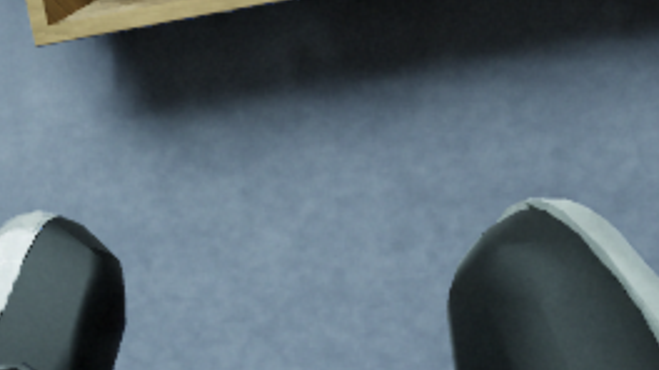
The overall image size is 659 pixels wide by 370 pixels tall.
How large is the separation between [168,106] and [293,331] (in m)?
0.046

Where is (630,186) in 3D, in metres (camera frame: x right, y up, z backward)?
(0.049, 0.000, -0.193)

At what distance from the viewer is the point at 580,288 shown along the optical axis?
13.2cm

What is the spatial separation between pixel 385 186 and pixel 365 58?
0.022 meters

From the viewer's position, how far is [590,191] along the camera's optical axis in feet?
0.638

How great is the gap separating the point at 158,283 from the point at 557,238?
0.093 metres

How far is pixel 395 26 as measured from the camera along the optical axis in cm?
19.4

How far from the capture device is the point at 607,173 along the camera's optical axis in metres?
0.193

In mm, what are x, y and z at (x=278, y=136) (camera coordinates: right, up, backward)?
(-9, 8, -200)

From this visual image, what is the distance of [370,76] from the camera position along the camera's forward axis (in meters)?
0.196

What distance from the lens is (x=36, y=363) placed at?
132mm

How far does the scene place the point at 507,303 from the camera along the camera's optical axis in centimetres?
13.5

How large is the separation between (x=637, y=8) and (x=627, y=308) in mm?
72

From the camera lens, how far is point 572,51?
0.624 ft

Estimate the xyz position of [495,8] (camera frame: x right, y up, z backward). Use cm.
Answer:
(2.7, 2.8, -19.1)

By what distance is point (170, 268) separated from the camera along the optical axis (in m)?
0.208
